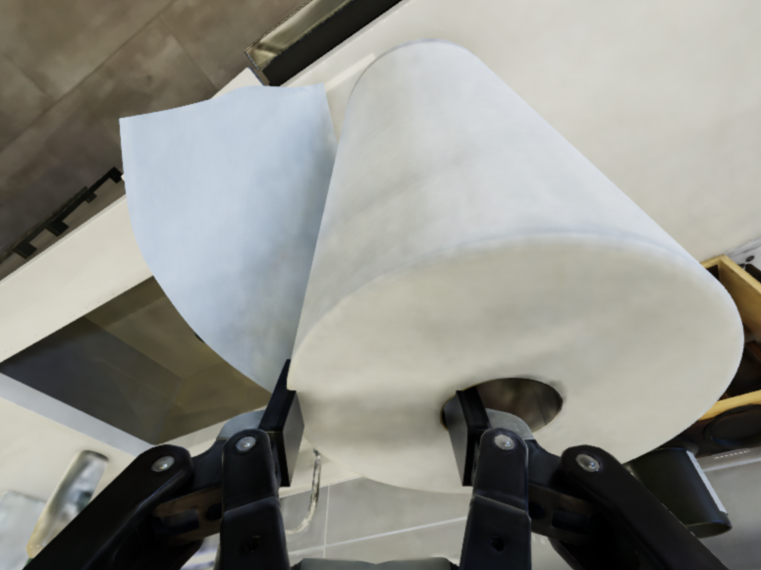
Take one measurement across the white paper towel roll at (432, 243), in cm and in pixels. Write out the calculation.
True size ≈ 13.5 cm
Endpoints: (296, 390), (546, 121)
Size in the image = √((546 - 296)² + (390 - 121)²) = 367 px
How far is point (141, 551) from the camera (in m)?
0.089
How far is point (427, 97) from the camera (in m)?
0.177
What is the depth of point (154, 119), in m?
0.135
